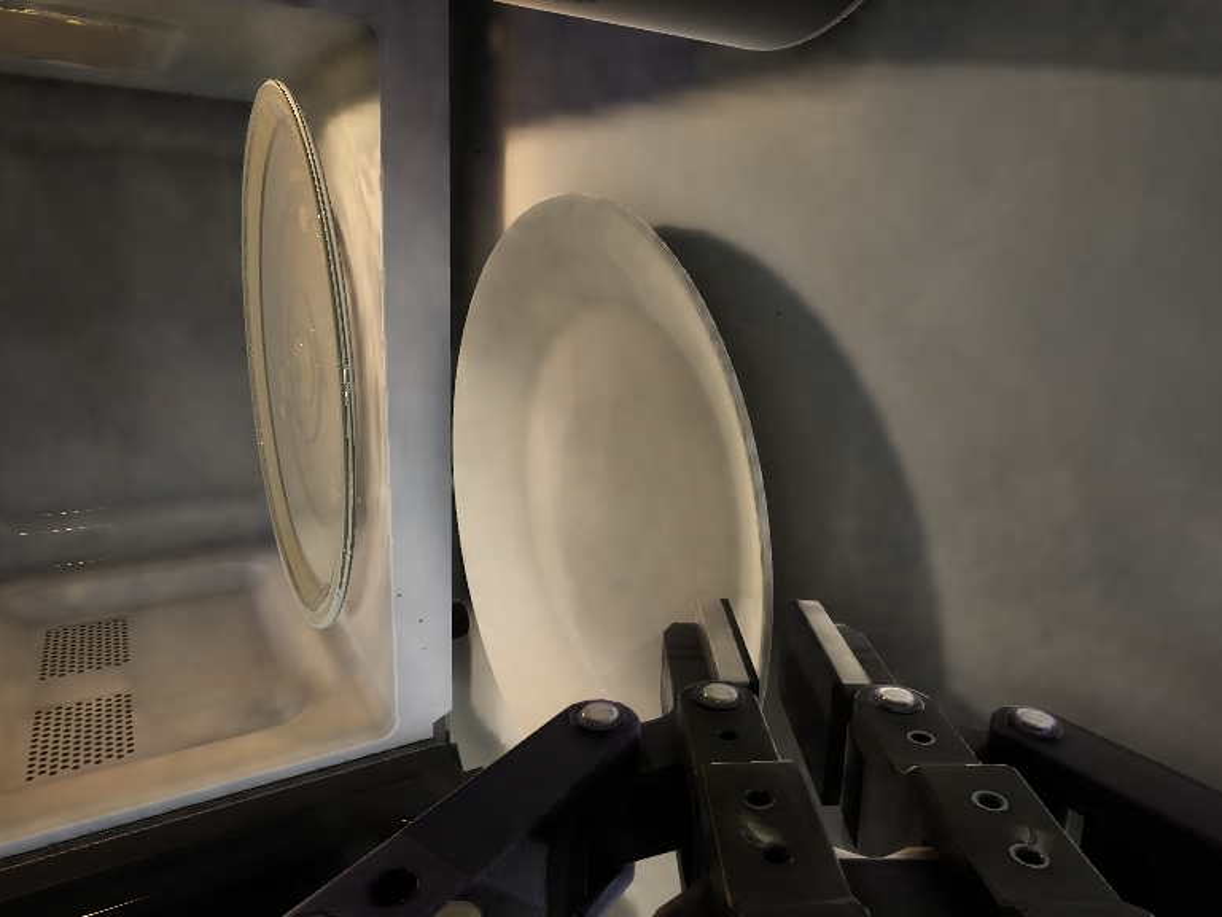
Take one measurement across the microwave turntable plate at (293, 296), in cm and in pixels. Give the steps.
Real size ~ 24.7 cm
Edges: (275, 79), (324, 626)
Apparent size = sqrt((324 - 275)**2 + (626 - 79)**2) = 549 px
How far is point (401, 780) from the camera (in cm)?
33.6
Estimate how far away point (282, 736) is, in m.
0.351
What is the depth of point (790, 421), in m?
0.186
